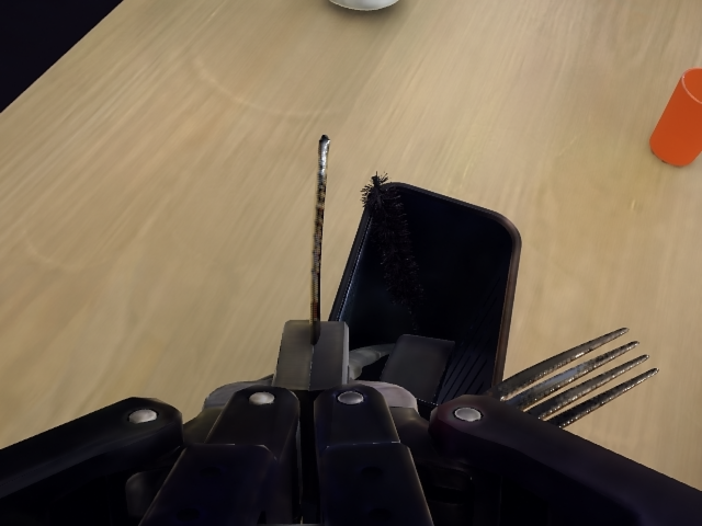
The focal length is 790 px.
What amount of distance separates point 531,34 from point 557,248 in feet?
0.67

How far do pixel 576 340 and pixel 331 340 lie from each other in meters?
0.29

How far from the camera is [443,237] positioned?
1.078 ft

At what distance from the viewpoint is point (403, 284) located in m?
0.33

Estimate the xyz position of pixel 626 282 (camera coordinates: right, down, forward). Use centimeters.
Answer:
(15.8, 1.1, 45.5)

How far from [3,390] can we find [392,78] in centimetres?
31.0

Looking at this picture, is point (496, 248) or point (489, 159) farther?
point (489, 159)

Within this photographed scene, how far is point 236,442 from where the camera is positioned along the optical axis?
0.11m

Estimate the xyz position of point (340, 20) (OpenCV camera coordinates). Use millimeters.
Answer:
(-7, -170, 556)

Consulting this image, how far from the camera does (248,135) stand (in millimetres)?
472

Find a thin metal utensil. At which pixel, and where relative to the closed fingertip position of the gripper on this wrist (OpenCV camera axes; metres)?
(315, 229), offset (0.001, -0.027, -0.039)

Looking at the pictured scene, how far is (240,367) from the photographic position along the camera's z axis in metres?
0.38

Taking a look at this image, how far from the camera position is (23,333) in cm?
36.9

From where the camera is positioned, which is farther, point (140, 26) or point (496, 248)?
point (140, 26)

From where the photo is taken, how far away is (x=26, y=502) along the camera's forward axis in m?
0.11

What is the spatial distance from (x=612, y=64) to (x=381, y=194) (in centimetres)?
35.3

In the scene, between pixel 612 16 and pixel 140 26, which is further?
pixel 612 16

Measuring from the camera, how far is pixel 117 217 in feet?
1.38

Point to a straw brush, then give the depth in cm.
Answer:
[378,193], 30.2 cm
